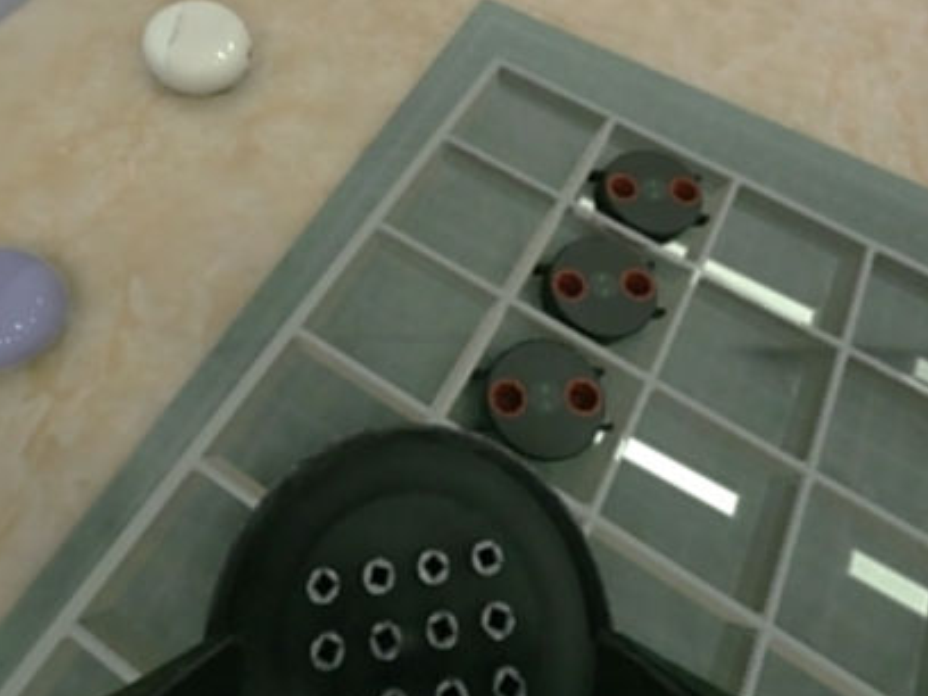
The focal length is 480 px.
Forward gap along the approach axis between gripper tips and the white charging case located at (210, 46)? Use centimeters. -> 17.6 cm.
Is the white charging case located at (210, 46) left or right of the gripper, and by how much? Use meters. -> 0.099 m left.
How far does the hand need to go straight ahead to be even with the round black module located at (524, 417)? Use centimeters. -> 6.9 cm.
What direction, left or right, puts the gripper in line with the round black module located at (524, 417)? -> Right.
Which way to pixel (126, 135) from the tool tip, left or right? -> Left.
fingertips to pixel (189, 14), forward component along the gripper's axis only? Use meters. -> 0.189 m.
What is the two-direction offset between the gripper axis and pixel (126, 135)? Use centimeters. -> 14.2 cm left, then 10.5 cm up.
